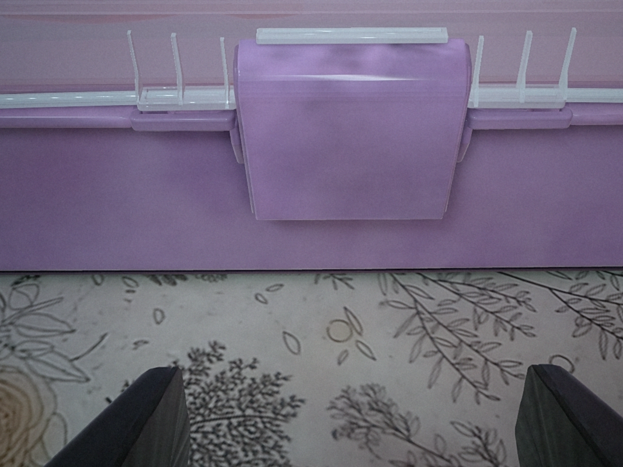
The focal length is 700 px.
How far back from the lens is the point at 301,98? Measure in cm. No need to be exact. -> 14 centimetres.
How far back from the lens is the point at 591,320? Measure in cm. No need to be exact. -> 20 centimetres.
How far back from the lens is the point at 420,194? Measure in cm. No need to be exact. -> 16 centimetres.
